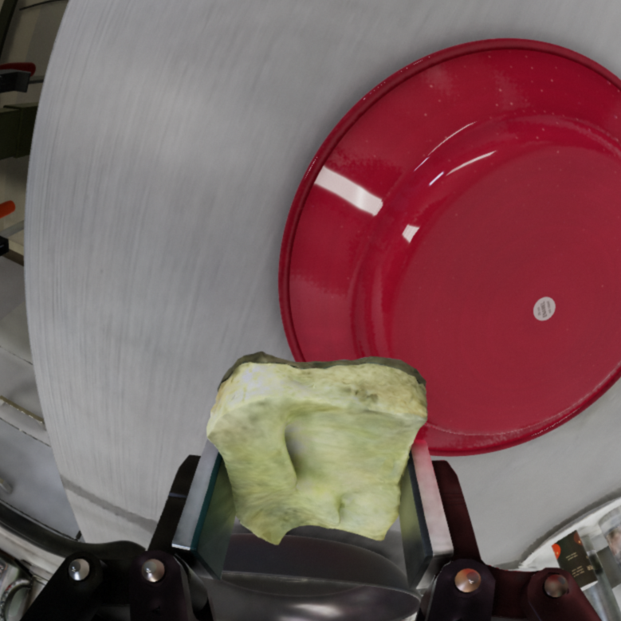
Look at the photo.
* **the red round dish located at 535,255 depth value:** 13.5 cm
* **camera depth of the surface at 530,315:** 15.1 cm
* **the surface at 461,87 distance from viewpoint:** 11.6 cm
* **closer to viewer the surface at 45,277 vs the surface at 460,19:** the surface at 460,19
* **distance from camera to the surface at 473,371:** 16.7 cm
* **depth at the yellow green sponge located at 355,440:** 8.2 cm
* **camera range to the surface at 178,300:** 18.0 cm
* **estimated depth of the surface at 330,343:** 17.9 cm
